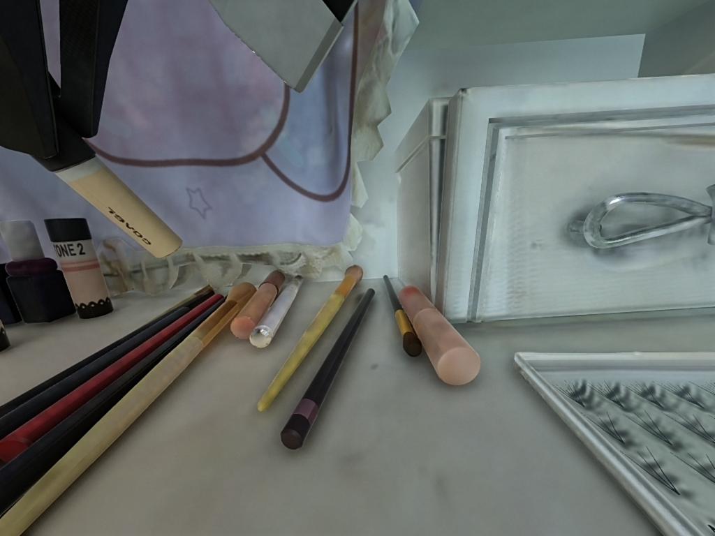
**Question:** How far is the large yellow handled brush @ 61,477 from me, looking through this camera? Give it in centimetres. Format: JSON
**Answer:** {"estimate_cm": 6.0}

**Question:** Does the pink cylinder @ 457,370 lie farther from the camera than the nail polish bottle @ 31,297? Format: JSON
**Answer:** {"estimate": false}

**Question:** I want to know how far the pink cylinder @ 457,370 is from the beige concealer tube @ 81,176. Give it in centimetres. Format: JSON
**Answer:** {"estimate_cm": 17.9}

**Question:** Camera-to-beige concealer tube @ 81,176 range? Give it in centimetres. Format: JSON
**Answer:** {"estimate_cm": 10.1}

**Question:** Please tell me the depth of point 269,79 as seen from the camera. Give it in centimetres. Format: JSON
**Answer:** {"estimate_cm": 18.6}

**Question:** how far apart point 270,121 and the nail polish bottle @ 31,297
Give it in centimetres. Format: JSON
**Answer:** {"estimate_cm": 21.8}

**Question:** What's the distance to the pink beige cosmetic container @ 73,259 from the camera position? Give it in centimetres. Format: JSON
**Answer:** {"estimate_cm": 16.6}

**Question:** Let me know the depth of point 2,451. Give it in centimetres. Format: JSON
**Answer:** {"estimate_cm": 6.6}

